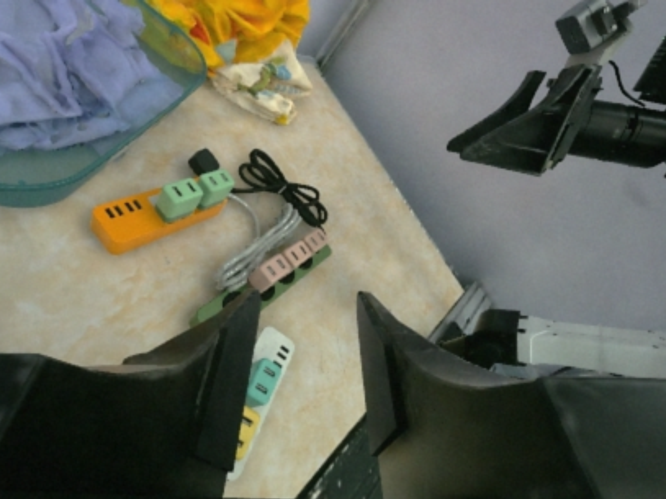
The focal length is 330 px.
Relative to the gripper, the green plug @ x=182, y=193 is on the left.
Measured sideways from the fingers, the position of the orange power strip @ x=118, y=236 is twenty-one centimetres left.
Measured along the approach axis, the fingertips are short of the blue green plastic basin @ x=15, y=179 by twenty centimetres.
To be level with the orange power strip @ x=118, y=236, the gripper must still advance sixteen centimetres.
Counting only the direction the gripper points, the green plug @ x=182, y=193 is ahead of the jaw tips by twenty centimetres.
